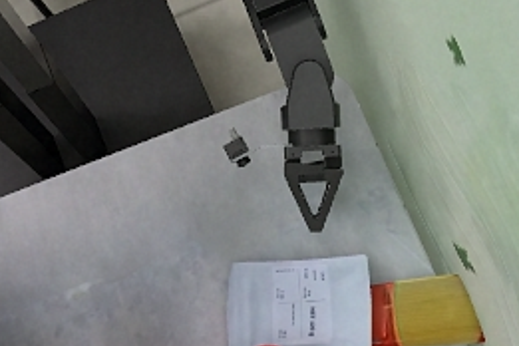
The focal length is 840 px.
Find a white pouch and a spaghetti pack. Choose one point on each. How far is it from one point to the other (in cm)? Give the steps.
White pouch: at (325, 311), depth ≈ 104.5 cm
Spaghetti pack: at (442, 297), depth ≈ 103.3 cm
Gap across the image ≈ 14.4 cm
Depth gap = 104.5 − 103.3 = 1.2 cm
Distance = √(gap across the image² + depth gap²) = √(14.4² + 1.2²) = 14.4 cm
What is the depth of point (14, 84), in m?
1.777
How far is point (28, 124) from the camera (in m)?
1.524
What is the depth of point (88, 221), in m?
1.152
